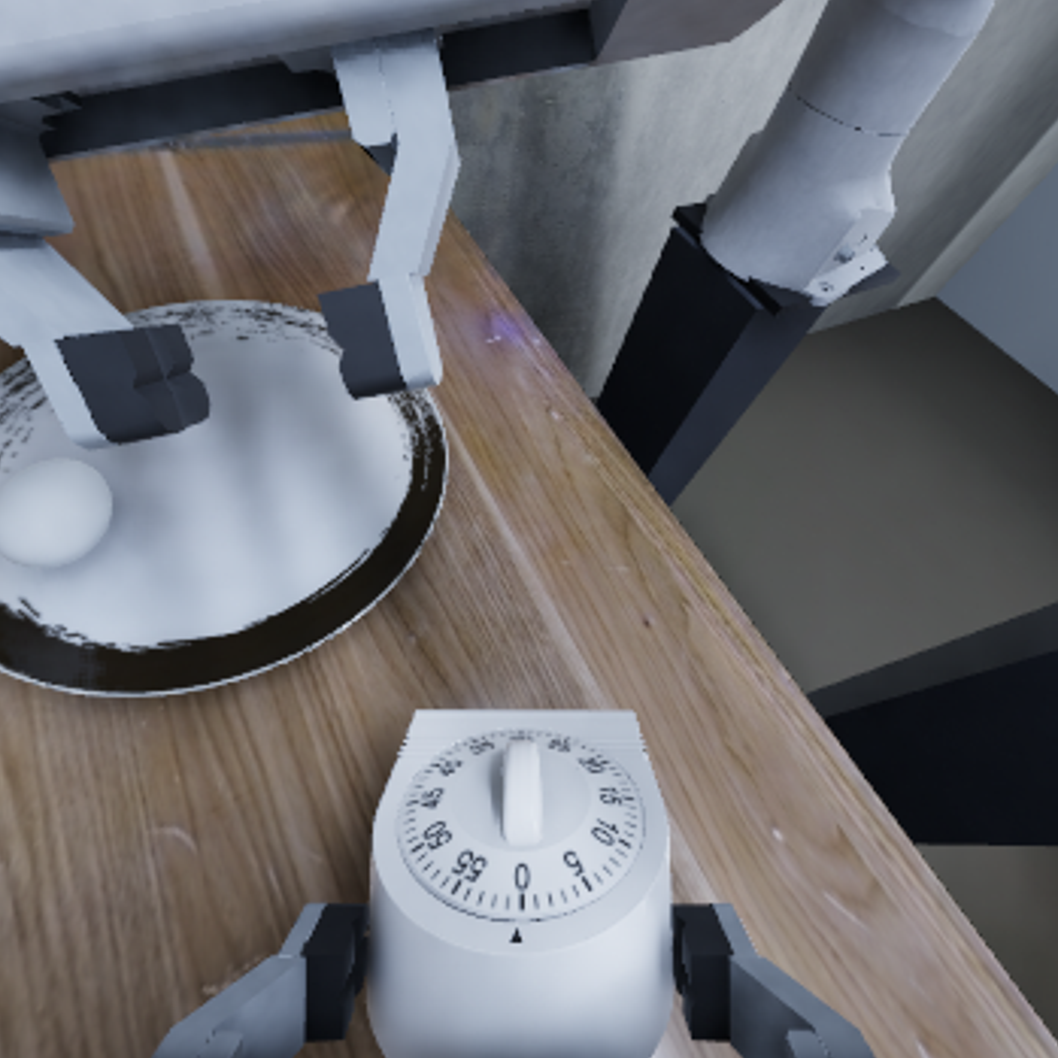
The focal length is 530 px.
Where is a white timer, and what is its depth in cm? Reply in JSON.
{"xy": [474, 813], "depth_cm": 13.5}
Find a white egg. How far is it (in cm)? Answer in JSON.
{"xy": [68, 498], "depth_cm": 24.6}
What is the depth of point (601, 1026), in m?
0.107
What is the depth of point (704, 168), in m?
1.124
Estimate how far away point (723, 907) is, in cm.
12.6
